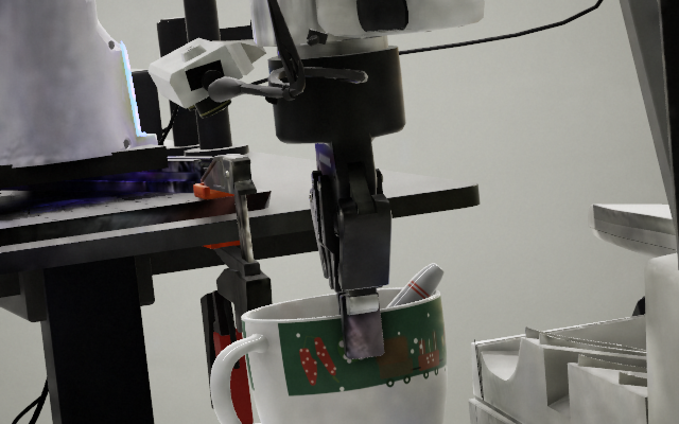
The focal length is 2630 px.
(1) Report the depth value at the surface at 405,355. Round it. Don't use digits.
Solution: one hundred fifty-two centimetres
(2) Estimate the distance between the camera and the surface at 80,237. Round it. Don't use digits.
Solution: one hundred eighty-nine centimetres
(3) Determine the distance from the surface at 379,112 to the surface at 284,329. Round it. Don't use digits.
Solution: fourteen centimetres
